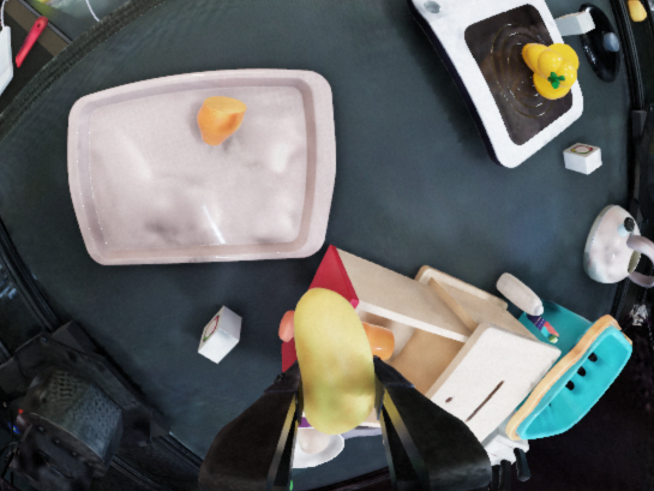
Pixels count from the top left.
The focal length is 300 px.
> What lateral offset do the fingertips have to make up to be aligned with the pale pink tray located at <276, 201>? Reply in plain English.
1.8 inches left or so.
> What lateral offset do the fingertips have to make up to be aligned with the squash located at <547, 69>? Reply in plain English.
6.2 inches right or so.
> In the wrist image, what vertical offset does the pale pink tray have from the end effector's pointing axis? Reply in plain English.
Shift 1.6 inches up to line up.
> Going 6.3 inches along the direction the fingers point: short of the squash located at <547, 69> still? Answer yes or no.
No.
> Is the pale pink tray beyond where the jaws end up after a 4 inches advance along their pointing direction? Answer yes or no.
Yes.
